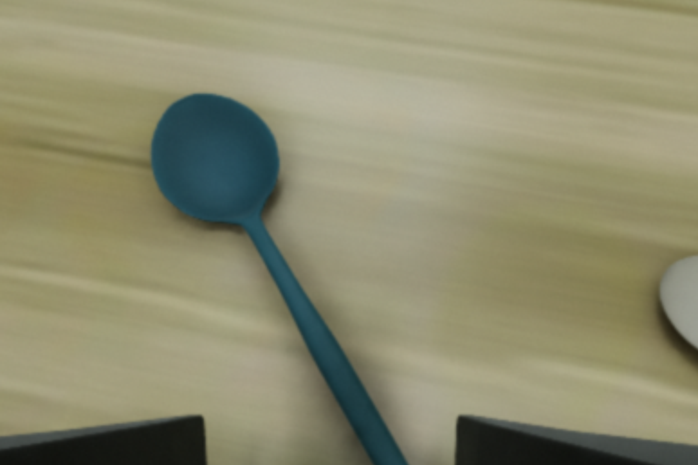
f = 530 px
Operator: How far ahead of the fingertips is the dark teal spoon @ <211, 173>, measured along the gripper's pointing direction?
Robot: 98 mm
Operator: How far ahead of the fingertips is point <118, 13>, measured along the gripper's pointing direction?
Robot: 153 mm
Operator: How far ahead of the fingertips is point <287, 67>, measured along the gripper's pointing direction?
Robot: 134 mm
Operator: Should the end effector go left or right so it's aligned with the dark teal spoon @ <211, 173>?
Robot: left
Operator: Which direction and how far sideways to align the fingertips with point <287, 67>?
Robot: 23 mm left
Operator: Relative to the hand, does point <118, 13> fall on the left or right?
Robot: left
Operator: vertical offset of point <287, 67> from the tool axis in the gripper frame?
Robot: 91 mm up
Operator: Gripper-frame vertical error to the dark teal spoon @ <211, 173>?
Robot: 50 mm up
